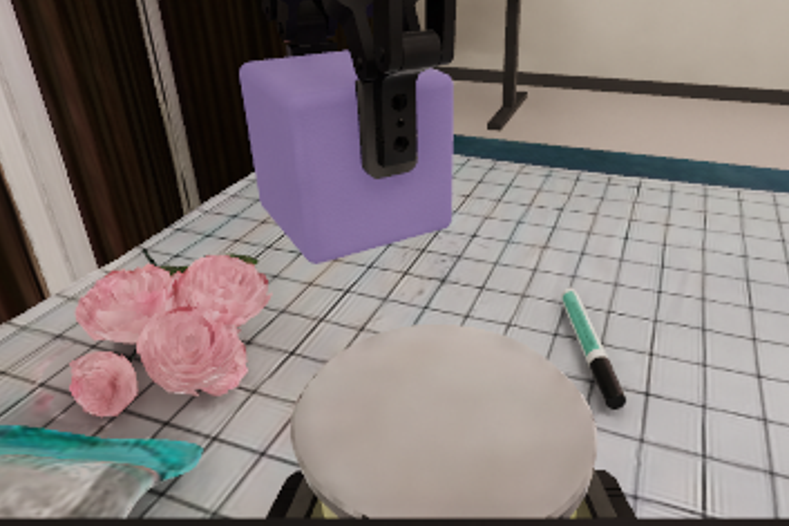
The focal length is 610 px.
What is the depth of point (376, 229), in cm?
25.8
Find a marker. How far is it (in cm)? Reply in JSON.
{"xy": [591, 339], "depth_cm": 47.0}
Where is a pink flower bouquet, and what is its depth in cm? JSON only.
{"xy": [170, 334], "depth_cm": 39.4}
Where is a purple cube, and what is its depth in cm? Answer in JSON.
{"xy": [293, 106], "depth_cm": 21.8}
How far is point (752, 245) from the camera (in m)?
0.63
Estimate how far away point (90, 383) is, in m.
0.42
